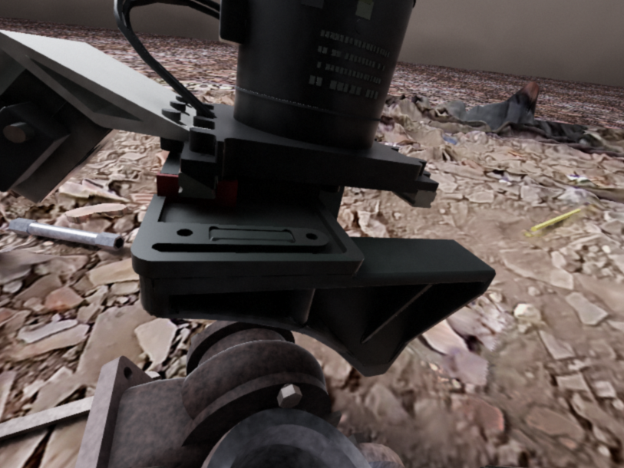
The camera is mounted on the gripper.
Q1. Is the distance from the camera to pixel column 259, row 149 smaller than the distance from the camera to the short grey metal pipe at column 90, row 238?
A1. Yep.

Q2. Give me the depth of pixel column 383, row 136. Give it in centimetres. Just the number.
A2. 81.4

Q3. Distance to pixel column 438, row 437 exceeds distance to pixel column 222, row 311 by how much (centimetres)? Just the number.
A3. 13.6

